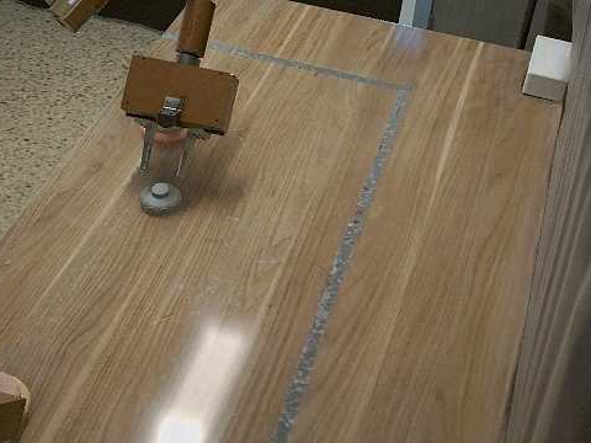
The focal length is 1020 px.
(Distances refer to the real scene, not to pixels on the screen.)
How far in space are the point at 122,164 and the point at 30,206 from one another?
16.4cm

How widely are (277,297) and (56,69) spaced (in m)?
2.168

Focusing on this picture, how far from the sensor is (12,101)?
10.468 feet

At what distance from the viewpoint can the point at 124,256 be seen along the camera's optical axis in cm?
144.1

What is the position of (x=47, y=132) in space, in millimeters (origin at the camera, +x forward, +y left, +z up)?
(3083, 747, 269)

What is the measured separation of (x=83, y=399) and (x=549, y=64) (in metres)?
1.034

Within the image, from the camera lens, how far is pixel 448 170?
1.640 meters

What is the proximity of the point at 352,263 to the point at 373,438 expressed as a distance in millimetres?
305

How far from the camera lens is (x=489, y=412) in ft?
4.172

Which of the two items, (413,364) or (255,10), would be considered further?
(255,10)

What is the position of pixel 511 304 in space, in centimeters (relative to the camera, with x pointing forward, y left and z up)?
(141.8, -30.0, -11.5)

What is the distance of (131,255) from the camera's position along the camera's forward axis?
1444 millimetres

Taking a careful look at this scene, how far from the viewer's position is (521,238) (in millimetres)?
1526

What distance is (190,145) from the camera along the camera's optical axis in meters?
1.494

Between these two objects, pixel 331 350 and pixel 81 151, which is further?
pixel 81 151

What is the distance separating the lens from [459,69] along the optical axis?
1871 mm

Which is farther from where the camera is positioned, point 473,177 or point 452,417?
point 473,177
